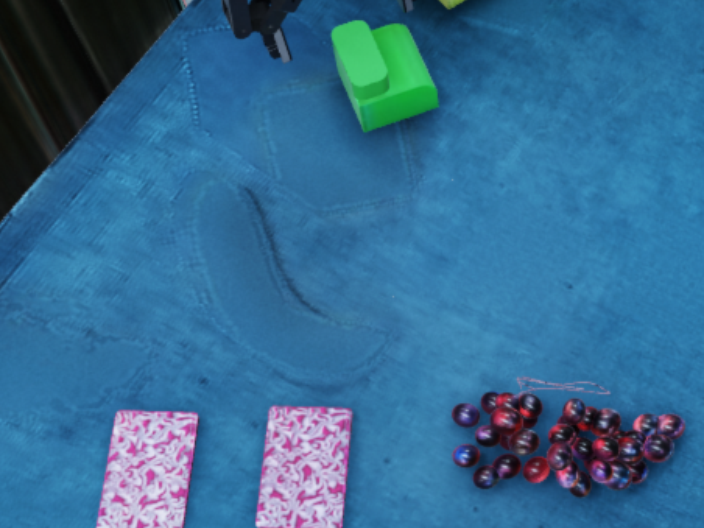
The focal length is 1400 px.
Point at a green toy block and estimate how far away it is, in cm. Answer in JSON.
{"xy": [397, 67], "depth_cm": 106.3}
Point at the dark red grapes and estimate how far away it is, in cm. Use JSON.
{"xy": [611, 468], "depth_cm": 92.3}
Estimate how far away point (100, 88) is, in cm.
169.9
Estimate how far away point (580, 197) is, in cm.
105.1
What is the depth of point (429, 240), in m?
1.038
